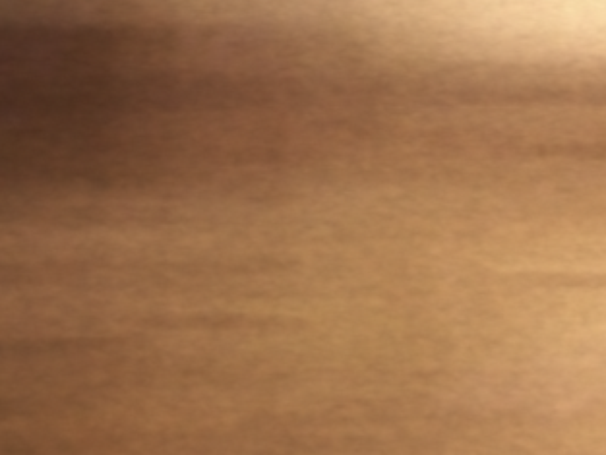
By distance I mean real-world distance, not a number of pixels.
Between pixel column 378, row 235 and pixel column 62, row 333, the distance is 0.12 m.
The Euclidean distance from pixel column 467, row 382 to pixel column 190, row 293 measures 0.10 m.
Looking through the camera, pixel column 535, row 303 is about 1.44 m away.
The scene depth at pixel column 119, row 90 is 1.55 m.
